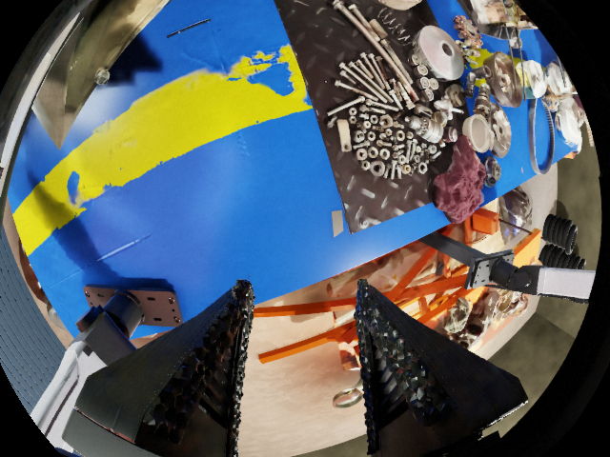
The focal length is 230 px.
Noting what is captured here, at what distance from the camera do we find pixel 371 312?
0.247 feet

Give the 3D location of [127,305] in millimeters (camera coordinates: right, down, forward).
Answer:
(-268, 116, 260)

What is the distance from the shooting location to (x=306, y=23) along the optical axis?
0.244 m

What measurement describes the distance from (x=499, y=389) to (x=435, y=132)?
359 millimetres

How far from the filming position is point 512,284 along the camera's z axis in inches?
14.01

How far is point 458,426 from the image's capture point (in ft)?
0.076

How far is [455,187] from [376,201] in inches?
5.78

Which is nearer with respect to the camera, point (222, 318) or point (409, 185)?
point (222, 318)

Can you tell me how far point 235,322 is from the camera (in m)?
0.074

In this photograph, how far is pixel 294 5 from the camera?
0.231m

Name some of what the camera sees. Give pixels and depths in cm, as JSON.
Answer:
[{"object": "maroon rag", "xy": [446, 193], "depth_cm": 32.9}, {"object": "toothed drive belt", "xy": [532, 153], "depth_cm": 39.0}, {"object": "small beige round cap", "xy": [479, 138], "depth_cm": 33.5}, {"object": "black chequered mat", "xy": [323, 49], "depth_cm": 26.2}]

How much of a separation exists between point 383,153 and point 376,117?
56 millimetres

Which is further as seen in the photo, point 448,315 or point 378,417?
point 448,315

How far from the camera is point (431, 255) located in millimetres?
1305

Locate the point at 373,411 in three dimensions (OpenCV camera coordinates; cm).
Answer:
(2.5, 6.6, 6.2)

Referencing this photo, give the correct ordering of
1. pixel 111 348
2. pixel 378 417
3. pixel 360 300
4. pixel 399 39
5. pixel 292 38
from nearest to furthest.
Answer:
pixel 378 417, pixel 360 300, pixel 111 348, pixel 292 38, pixel 399 39

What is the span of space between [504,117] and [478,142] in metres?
0.135

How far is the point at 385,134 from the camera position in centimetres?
30.3
